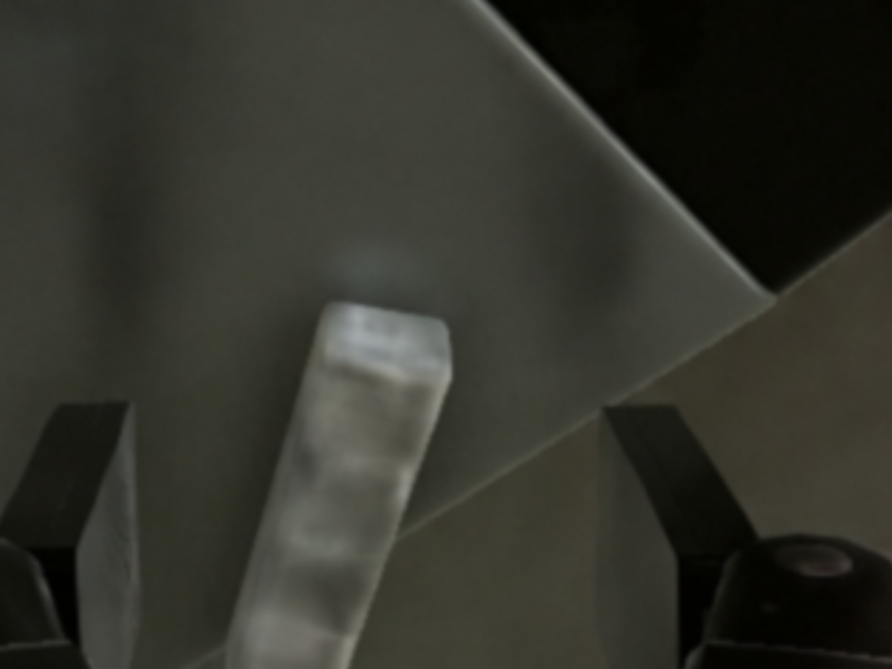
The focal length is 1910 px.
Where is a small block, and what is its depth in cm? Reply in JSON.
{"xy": [362, 492], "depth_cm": 17.7}
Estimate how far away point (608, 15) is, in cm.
15.8
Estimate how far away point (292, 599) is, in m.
0.187
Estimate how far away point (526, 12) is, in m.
0.157
